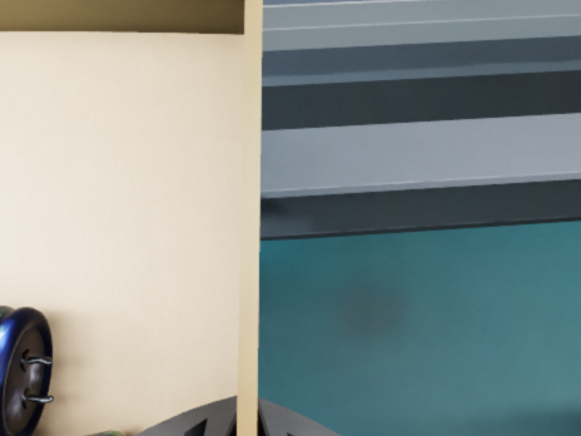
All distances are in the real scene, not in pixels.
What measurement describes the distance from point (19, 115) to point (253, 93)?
11.1 centimetres

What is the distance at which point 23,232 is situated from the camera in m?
0.15

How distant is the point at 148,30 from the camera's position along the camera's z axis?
166mm

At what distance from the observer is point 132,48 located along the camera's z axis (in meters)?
0.17

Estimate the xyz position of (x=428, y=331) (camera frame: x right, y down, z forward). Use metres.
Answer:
(0.137, 0.114, 0.588)

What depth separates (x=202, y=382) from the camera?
0.15m

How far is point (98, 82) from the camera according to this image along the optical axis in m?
0.16

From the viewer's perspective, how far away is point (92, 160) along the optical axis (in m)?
0.16

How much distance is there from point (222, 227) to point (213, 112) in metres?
0.04

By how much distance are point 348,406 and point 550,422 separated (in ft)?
0.62

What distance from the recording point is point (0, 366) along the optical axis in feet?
0.39

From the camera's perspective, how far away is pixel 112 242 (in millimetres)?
157

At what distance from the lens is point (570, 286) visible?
0.63 metres

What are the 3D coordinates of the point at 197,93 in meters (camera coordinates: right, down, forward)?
(-0.030, -0.039, 0.166)

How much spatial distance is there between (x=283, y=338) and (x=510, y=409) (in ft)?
0.73

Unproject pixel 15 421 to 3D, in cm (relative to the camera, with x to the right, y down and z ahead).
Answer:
(-6.7, 4.9, 12.9)
